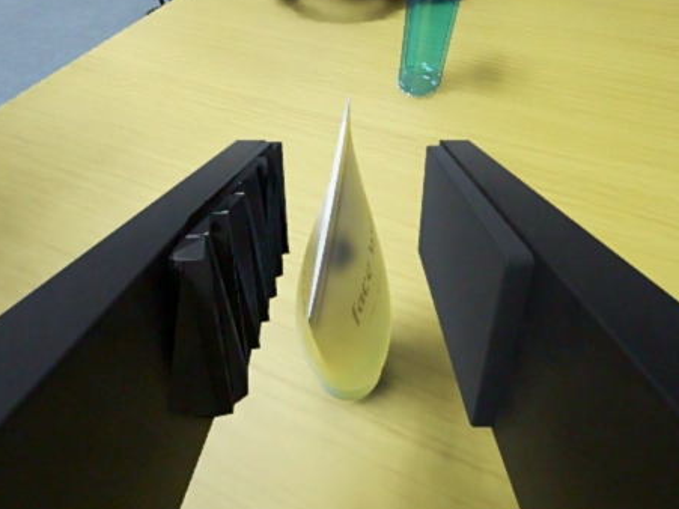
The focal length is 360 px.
Question: Pick the farther one: the translucent bottle near (423, 17) or point (417, 410). Format: JSON
Answer: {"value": "translucent bottle near (423, 17)"}

Question: Which one is farther, camera-wise: point (369, 173) or point (240, 479)? Format: JSON
Answer: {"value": "point (369, 173)"}

Question: Identify the one closer to the camera: point (389, 360) or point (140, 179). Format: JSON
Answer: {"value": "point (389, 360)"}

Question: Point (288, 88) closer than point (365, 172)? Format: JSON
Answer: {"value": false}

Question: Find the distance between the translucent bottle near (423, 17) and point (288, 88). Report lengths in inches. No need to be exact. Format: JSON
Answer: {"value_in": 5}

Question: Estimate the true distance between point (389, 360) and point (240, 479). Report lengths in inches. No need to be exact. Format: JSON
Answer: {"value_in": 3}

